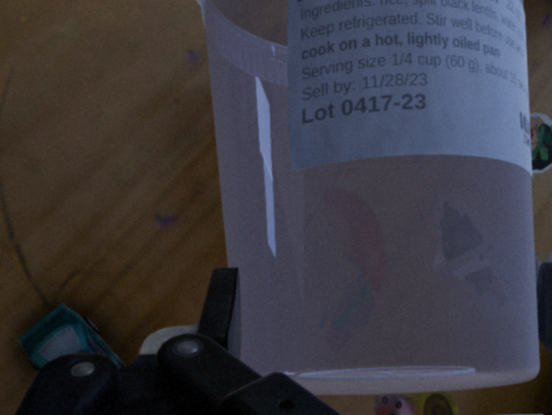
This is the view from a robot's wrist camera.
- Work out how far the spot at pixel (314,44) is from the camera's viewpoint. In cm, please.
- 14.4 centimeters
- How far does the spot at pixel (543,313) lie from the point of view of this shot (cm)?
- 15.2 centimeters
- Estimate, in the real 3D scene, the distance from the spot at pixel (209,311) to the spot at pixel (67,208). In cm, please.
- 13.3 centimeters
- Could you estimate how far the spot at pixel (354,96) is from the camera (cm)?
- 13.9 centimeters
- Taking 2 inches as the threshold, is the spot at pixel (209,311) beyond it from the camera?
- yes
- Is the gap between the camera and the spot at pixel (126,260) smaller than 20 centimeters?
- no
